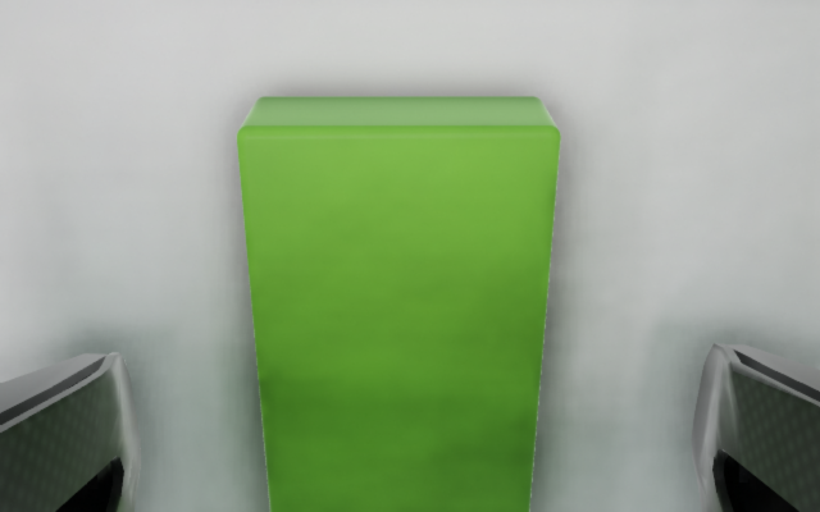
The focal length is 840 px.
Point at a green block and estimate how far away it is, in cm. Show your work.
Pixel: (447, 333)
Opposite edges: (251, 304), (547, 304)
Span in the image = 547 − 251 = 296 px
Actual span ≈ 3.0 cm
Distance from the camera = focal length × actual span / span in the image = 840 × 3.0 / 296 = 8.5 cm
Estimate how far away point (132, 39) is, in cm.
8.7
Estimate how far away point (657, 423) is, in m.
0.108
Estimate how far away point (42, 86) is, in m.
0.089
